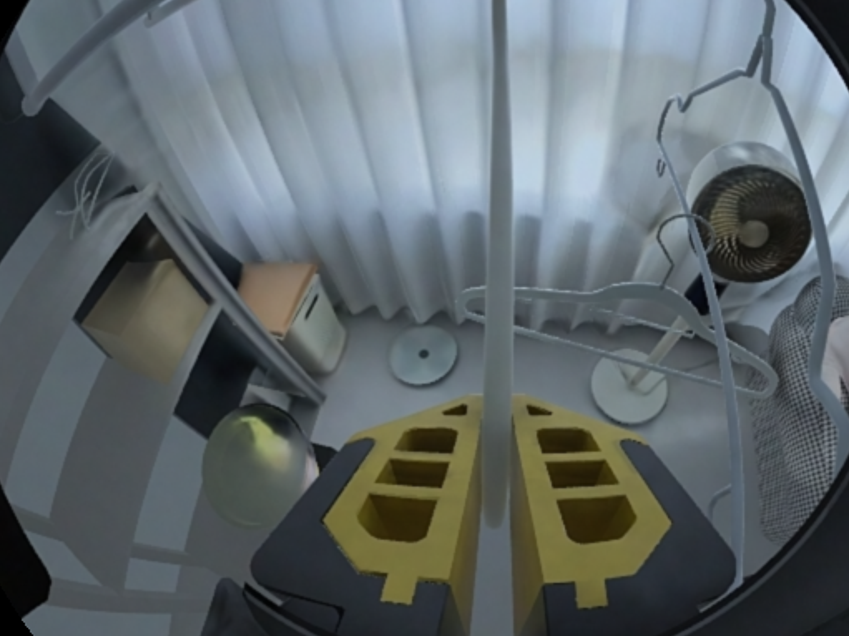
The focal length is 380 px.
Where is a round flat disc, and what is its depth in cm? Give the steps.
Position in the image: (432, 359)
Endpoints: (385, 352), (456, 352)
Span in pixels = 456 - 385 = 71 px
Actual span ≈ 29.7 cm
Depth = focal length × actual span / span in pixels = 380 × 29.7 / 71 = 159.0 cm
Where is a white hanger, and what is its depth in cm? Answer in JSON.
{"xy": [504, 205], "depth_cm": 8.6}
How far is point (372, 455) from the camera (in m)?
0.063
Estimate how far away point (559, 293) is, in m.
0.358
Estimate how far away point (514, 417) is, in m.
0.079
